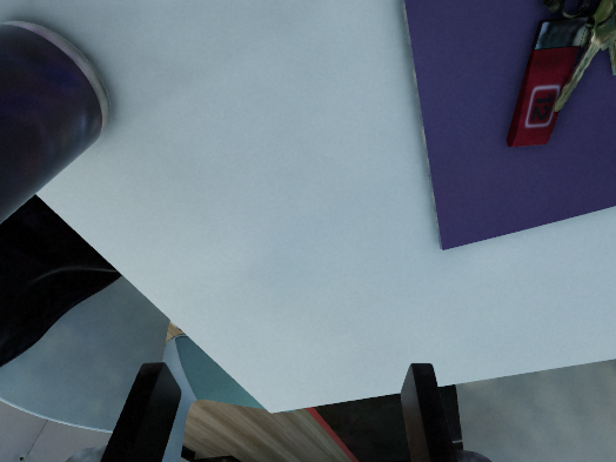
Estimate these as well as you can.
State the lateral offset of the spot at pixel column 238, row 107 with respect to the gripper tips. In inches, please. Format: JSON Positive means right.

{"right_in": -2.2}

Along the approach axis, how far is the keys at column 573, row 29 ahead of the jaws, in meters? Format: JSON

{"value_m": 0.200}

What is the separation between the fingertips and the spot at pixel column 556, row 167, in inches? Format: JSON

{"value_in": 11.8}

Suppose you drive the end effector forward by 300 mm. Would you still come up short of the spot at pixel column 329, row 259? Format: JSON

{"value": false}

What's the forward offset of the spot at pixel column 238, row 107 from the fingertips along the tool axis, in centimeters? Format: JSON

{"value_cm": 22.4}

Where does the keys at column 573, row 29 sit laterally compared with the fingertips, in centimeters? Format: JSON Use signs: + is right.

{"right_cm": 17.5}

